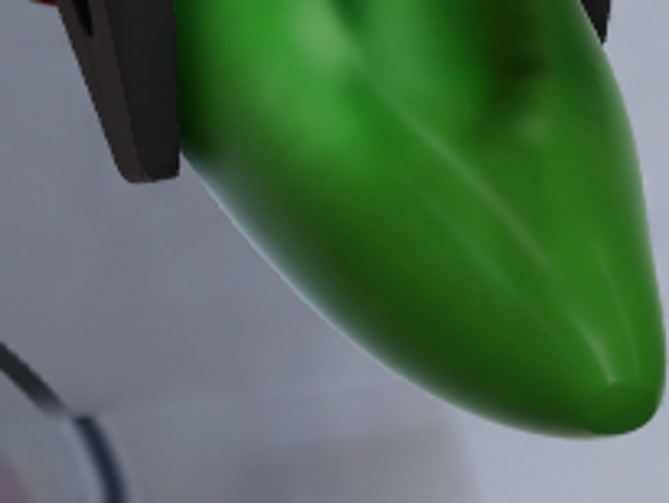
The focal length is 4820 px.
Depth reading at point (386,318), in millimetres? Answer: 440 millimetres
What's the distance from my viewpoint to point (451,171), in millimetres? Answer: 436 millimetres
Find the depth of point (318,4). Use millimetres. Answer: 453 millimetres
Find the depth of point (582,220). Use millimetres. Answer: 433 millimetres
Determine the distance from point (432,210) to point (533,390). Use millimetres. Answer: 19 millimetres
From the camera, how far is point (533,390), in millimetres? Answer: 429 millimetres
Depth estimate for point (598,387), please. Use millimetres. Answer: 425 millimetres
